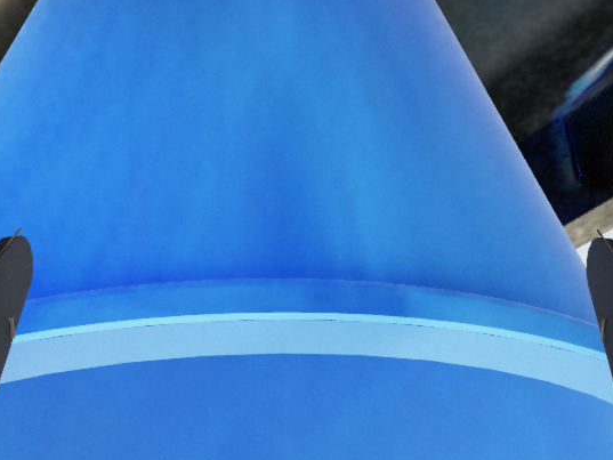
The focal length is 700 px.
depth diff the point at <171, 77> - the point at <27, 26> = -77 millimetres
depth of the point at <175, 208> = 144 millimetres
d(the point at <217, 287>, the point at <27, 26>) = 189 millimetres
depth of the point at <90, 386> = 353 millimetres
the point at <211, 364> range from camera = 392 millimetres
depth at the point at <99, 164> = 159 millimetres
